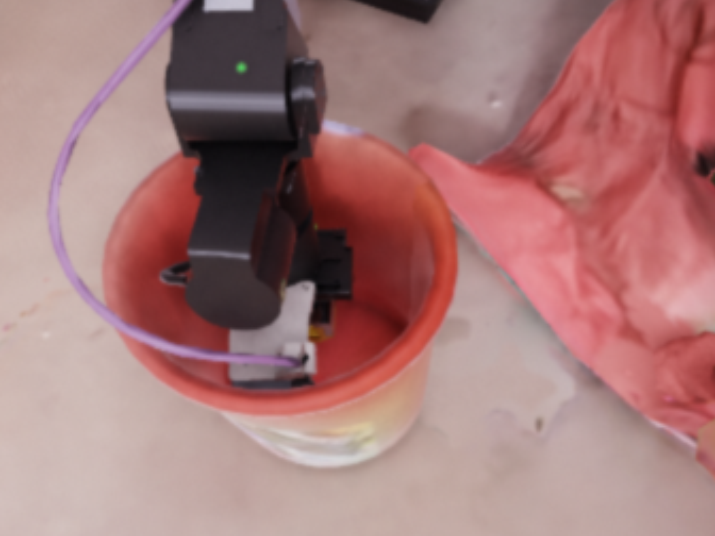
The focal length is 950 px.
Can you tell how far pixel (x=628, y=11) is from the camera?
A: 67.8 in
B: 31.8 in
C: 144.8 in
B: 31.8 in
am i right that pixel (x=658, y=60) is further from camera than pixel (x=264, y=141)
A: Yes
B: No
A: Yes
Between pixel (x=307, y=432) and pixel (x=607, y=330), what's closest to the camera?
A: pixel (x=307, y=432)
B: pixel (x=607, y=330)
A: pixel (x=307, y=432)
